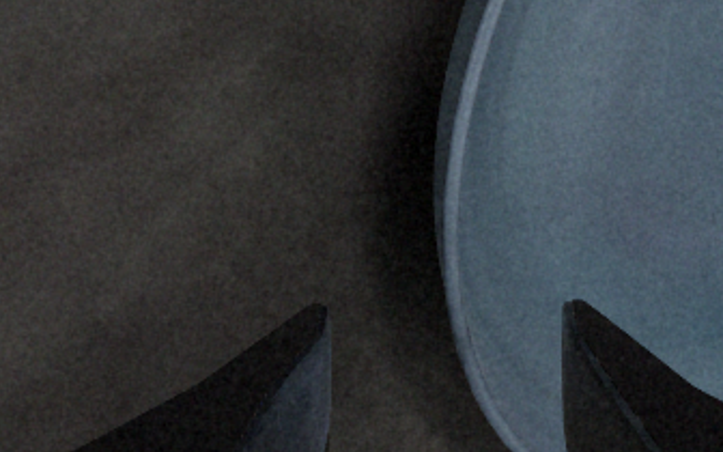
which one closer to camera, the spot at (500, 351) or the spot at (205, 216)?
Answer:
spot at (205, 216)
What is the Euclidean distance between the spot at (500, 351) and the spot at (239, 177) (cm)? Just the number.
Answer:
6.8
Tell me the distance from the viewpoint to the spot at (313, 160). Give it in cm. Just the number.
Answer:
22.7
Depth-wise, how much farther is the spot at (138, 16) than the spot at (160, 444) (cm)? Just the number.
Answer:
6.7
Camera distance of the spot at (239, 177) (cm)? Just the number.
Answer:
22.1
At what distance from the camera does the spot at (446, 438) appear (cm)? Just the number.
Answer:
27.7
Please compute the straight-line distance between the spot at (446, 438) and the spot at (160, 444). Give it in cm. Just the number.
Answer:
15.2
Estimate the true distance between the spot at (138, 16) and the spot at (313, 160). Give it in cm. Just the number.
Answer:
4.3
